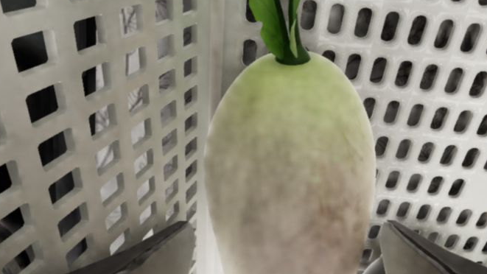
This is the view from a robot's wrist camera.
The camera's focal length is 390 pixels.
Query: Identify whether the surface at (367, 251) is left or right of the gripper in the image.
Result: right
Query: how much distance between gripper fingers and the surface at (242, 36)
Measure in centimetres. No need to be exact.
Result: 7
